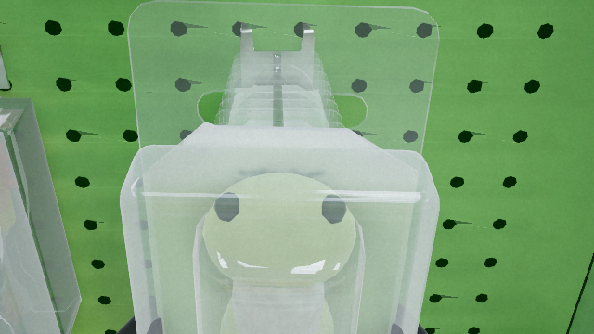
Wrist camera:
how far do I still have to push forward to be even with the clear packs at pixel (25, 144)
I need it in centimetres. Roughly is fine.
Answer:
Approximately 15 centimetres
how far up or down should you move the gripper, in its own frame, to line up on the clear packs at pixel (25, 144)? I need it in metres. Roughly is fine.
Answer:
0.05 metres down
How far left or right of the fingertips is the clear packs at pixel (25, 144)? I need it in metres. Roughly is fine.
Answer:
0.11 metres to the left
